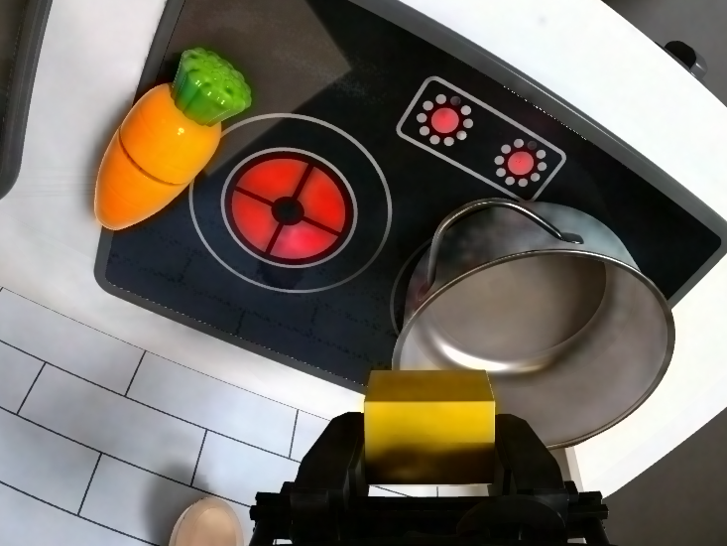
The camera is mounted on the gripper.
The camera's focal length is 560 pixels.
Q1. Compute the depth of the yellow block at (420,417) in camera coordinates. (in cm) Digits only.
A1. 16.0

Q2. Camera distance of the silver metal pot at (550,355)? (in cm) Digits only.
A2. 28.4

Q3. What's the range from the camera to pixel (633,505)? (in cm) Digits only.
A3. 139.5

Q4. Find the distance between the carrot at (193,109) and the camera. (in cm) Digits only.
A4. 18.5

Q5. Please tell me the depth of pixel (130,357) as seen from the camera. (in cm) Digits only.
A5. 30.0

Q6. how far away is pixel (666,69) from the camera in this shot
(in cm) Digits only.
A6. 19.4

